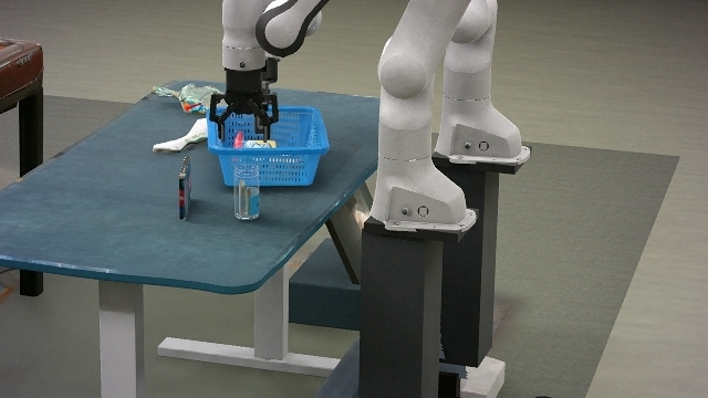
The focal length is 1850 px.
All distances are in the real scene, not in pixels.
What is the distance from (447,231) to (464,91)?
1.832 ft

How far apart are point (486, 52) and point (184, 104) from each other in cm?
84.2

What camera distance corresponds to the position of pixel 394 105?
3844mm

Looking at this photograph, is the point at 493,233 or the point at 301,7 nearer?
the point at 301,7

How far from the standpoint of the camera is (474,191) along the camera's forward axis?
170.31 inches

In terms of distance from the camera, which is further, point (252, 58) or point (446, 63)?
point (446, 63)

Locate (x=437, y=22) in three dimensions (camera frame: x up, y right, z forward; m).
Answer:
(0.355, 0.168, 3.729)

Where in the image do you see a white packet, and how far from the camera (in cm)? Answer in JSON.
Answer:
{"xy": [191, 139], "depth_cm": 442.8}

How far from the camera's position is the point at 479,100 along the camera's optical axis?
14.075 ft

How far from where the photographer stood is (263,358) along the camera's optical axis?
195.75 inches

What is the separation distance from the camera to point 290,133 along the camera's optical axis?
4400 mm

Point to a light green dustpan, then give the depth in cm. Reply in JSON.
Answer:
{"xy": [198, 104], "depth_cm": 467.5}

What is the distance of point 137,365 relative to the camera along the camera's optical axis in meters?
3.897

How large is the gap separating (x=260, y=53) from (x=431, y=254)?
1.835 feet

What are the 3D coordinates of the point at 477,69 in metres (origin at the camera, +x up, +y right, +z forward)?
(0.299, 0.284, 4.265)

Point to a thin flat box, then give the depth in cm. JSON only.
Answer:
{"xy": [183, 215], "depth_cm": 391.7}

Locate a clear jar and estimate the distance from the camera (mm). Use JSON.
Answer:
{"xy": [249, 194], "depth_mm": 3902}

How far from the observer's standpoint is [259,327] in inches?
194.86

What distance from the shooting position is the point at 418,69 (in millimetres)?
3702

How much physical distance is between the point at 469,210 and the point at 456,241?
0.146 meters
